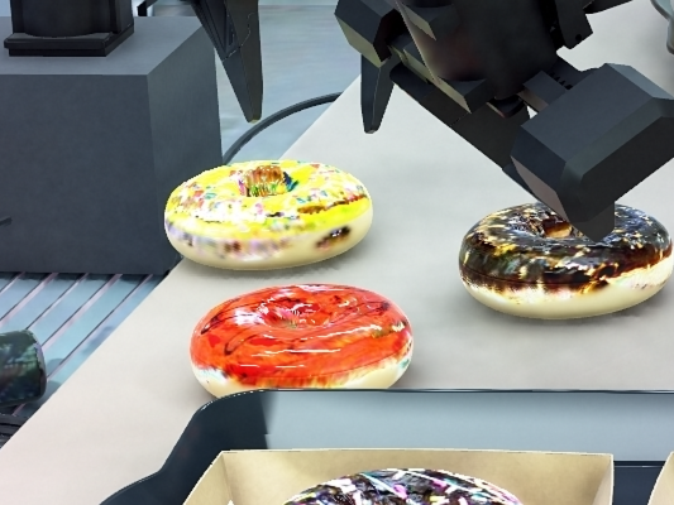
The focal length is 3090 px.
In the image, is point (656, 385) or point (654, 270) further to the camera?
point (654, 270)

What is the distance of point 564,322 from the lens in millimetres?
1344

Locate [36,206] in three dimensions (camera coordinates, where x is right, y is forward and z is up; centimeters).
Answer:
(-18.0, 184.8, 2.8)

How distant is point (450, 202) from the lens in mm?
1522

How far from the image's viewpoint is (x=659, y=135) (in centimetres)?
121.0

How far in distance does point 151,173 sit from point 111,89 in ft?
0.181

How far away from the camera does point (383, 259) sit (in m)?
1.443

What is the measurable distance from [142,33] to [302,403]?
732 mm

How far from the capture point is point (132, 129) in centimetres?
181.7

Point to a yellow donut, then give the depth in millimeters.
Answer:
[213,222], 1426 millimeters

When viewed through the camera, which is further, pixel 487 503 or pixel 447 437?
pixel 447 437

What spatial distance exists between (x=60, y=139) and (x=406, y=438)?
67.9 centimetres

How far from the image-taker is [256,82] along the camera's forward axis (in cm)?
146.5

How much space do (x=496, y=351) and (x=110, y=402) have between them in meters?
0.166

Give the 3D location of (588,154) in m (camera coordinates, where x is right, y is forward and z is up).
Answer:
(0.098, 1.200, 0.038)

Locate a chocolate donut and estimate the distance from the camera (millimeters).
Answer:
(503,269), 1339 millimeters

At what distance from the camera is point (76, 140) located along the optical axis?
5.997 feet

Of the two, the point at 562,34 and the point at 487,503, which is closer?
the point at 487,503

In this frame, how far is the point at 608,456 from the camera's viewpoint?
109.4 cm
